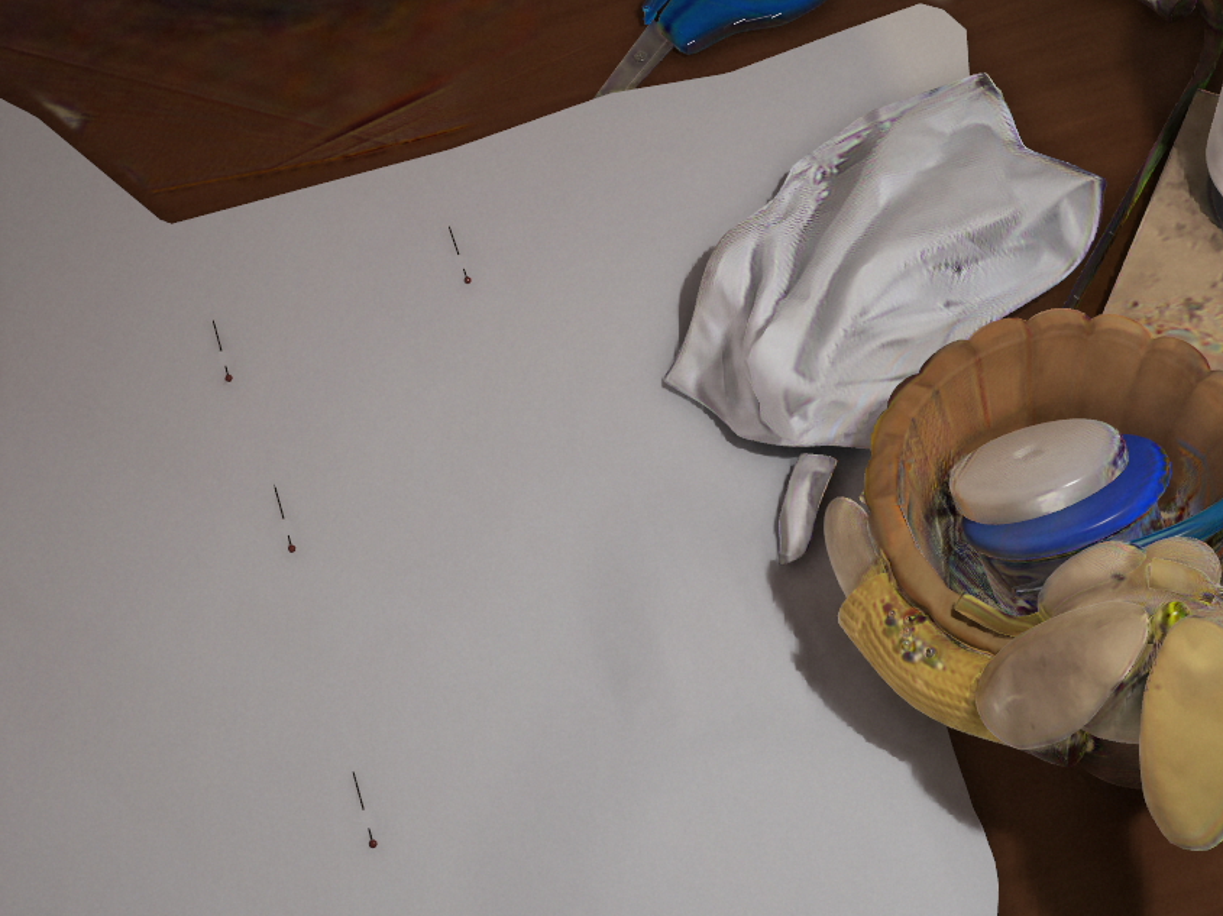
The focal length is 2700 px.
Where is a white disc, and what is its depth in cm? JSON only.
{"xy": [1052, 481], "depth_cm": 93.1}
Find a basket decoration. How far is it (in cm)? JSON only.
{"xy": [1139, 646], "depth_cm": 82.9}
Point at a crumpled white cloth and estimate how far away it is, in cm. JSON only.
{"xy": [870, 239], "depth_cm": 103.3}
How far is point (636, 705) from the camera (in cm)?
95.3
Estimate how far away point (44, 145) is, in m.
1.121
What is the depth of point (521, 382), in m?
1.044
